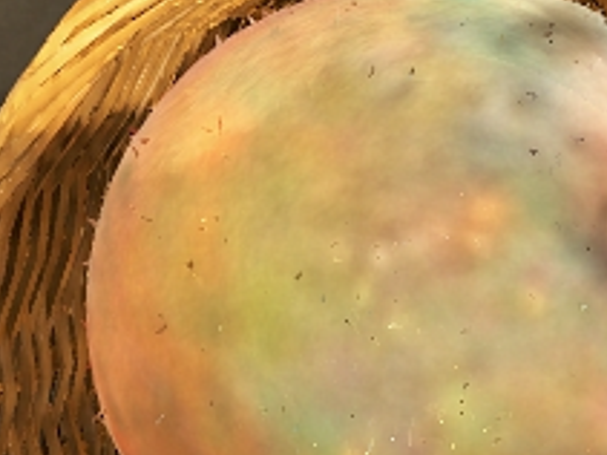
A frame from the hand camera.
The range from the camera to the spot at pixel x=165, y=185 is 7in.
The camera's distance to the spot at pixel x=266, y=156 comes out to 6in.
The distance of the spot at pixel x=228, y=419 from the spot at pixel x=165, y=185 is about 1in.
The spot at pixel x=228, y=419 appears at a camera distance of 6in.
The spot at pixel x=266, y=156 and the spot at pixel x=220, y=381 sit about 1in from each other.
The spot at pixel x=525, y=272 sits 6in from the camera.
